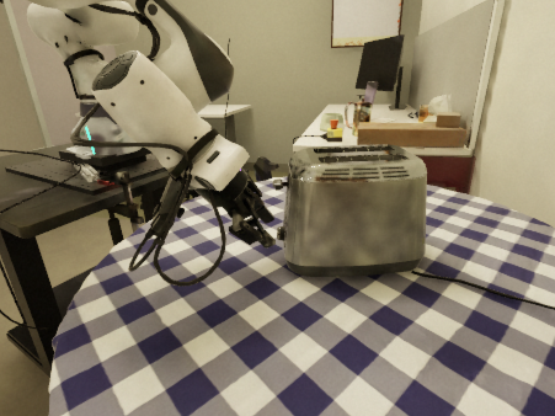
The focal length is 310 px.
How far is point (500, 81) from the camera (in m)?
1.140
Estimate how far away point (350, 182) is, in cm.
45.2
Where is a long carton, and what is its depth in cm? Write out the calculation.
Location: (396, 137)
Opposite edges: (358, 134), (464, 136)
Span in the image = √((464 - 358)² + (136 - 134)²) = 106 px
Actual span ≈ 43.2 cm
Distance = focal length · actual span / span in the image = 310 · 43.2 / 106 = 126.3 cm
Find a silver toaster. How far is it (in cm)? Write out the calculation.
Location: (351, 186)
Opposite edges: (284, 212), (425, 208)
Span in the image = √((425 - 284)² + (212 - 208)²) = 141 px
Actual span ≈ 22.2 cm
Distance = focal length · actual span / span in the image = 310 · 22.2 / 141 = 48.8 cm
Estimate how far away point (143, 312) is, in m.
0.449
